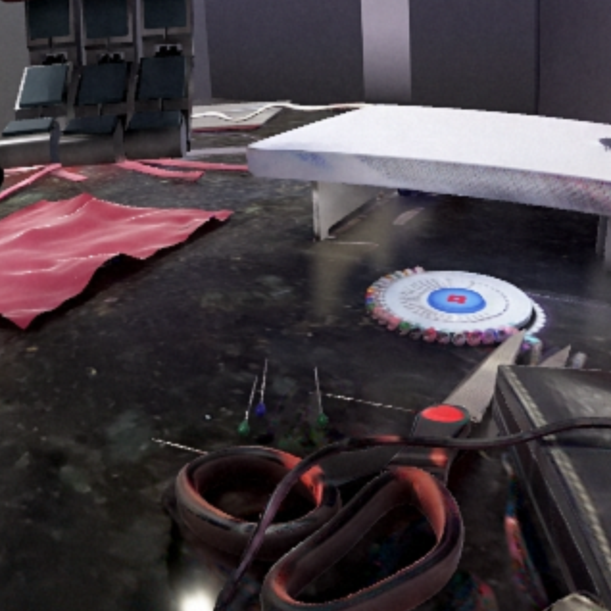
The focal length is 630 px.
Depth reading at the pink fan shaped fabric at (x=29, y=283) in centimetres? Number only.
34.1
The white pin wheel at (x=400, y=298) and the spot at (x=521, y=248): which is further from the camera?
spot at (x=521, y=248)
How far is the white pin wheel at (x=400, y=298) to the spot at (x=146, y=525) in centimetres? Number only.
16.9
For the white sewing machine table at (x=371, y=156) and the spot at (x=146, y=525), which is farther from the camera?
white sewing machine table at (x=371, y=156)
